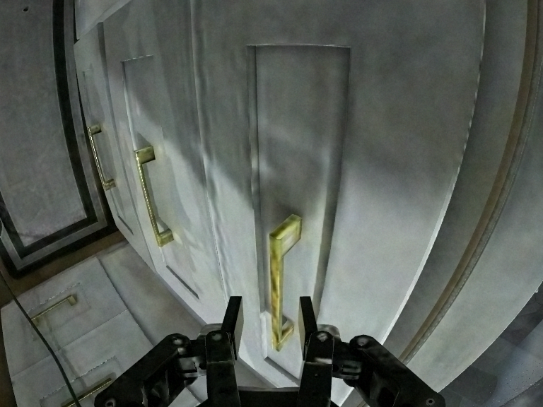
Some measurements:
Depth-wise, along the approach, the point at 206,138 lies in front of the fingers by 7cm.
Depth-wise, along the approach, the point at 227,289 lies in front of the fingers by 13cm.
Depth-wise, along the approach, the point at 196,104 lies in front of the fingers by 8cm.
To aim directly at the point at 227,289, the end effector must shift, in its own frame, down.
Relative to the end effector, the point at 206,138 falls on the left.
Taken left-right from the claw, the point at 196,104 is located 6cm left.
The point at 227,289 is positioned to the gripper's left.
